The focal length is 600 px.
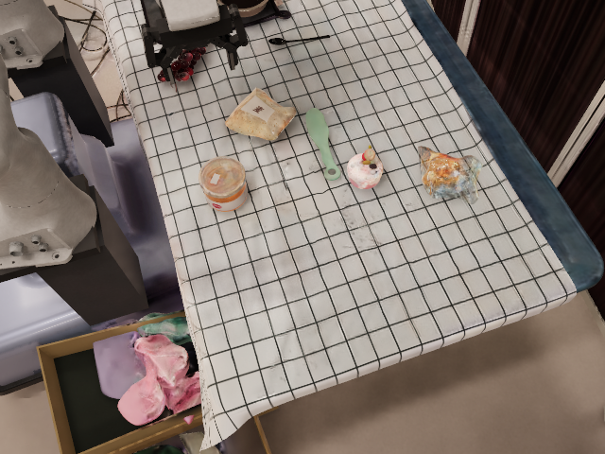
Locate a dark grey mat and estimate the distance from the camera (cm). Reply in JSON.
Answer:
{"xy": [272, 5], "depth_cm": 139.5}

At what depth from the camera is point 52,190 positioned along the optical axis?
0.99 meters

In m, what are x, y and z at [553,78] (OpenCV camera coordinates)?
(0.600, -0.356, 1.448)

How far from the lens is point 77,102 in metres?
1.47

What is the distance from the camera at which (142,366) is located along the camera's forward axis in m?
1.42

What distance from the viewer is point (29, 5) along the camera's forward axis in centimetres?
124.1

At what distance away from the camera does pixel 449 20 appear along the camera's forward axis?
6.239 feet

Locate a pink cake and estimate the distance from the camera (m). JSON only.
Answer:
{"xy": [366, 174], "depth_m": 1.131}

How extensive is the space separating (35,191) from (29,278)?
1.903 feet

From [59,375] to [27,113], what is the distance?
0.63 m

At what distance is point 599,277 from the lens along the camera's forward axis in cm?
106.4

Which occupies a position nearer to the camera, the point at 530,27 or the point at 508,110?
the point at 530,27

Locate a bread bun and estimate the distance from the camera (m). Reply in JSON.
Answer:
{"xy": [446, 183], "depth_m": 1.113}

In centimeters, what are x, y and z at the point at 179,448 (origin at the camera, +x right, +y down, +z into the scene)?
(-27.9, 50.0, 135.1)

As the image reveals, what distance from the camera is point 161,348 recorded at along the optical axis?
4.567 ft

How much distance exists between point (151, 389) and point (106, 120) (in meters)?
0.73

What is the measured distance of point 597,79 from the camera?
4.300 feet

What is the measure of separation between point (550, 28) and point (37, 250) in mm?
1210

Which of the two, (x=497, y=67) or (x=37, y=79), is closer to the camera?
(x=37, y=79)

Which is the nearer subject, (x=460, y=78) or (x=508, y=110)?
(x=460, y=78)
